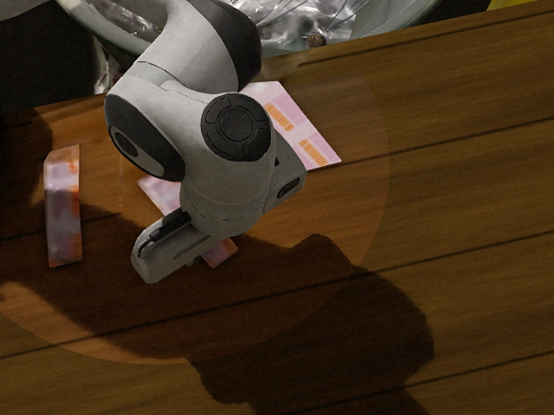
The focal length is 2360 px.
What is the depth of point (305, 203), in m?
2.567
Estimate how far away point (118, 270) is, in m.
2.520
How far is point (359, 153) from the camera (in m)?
2.602
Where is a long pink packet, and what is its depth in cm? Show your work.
Location: (61, 215)
Endpoints: (44, 206), (78, 205)
Apparent size = √((78 - 44)² + (206 - 205)²) = 34 px
Real size ≈ 3.7 cm
Distance from the camera = focal length × real size / apparent size = 2360 × 3.7 / 34 = 256.8 cm
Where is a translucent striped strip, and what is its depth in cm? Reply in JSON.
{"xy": [349, 11], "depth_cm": 282.8}
